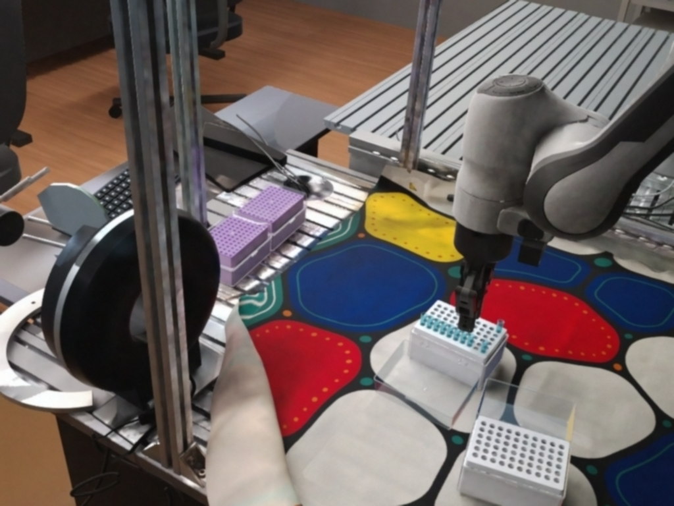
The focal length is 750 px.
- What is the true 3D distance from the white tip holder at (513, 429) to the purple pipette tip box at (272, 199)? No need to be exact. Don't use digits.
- Twenty-four inches.
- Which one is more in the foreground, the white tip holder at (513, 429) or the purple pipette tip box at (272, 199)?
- The white tip holder.
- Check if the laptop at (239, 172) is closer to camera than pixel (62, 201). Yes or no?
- No.
